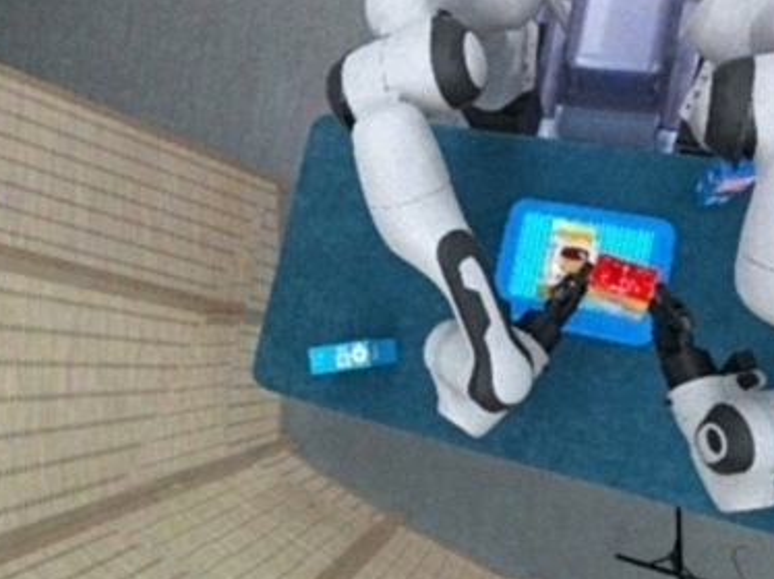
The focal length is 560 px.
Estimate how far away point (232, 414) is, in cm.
185.8
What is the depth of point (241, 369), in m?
1.91
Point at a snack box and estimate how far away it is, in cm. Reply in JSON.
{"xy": [328, 360], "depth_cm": 116.0}
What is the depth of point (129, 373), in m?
1.46
